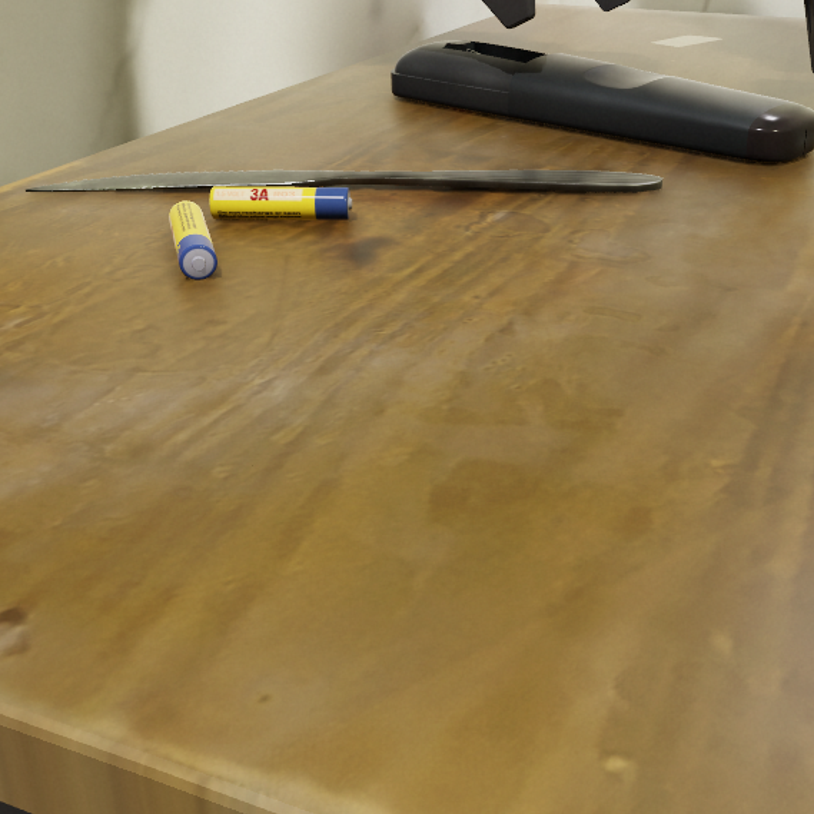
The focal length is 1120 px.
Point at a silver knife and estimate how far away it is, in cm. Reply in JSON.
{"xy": [538, 180], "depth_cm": 38.1}
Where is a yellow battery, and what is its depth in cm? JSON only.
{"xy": [318, 208], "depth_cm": 35.1}
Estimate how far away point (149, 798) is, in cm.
15.0
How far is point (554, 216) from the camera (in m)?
0.36
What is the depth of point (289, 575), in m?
0.18
